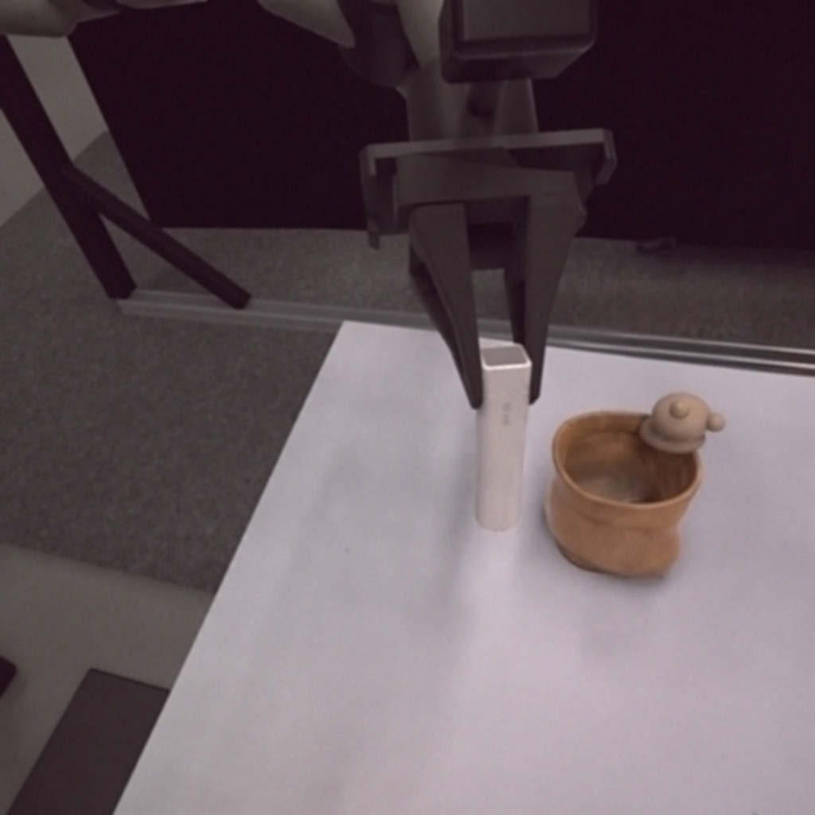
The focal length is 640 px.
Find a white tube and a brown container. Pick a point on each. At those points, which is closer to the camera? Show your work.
White tube: pixel (501, 391), depth ≈ 25.7 cm
Brown container: pixel (639, 489), depth ≈ 40.7 cm
Compare the depths: 25.7 < 40.7
Answer: white tube
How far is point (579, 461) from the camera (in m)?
0.398
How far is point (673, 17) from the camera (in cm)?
119.7
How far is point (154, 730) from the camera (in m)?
0.346
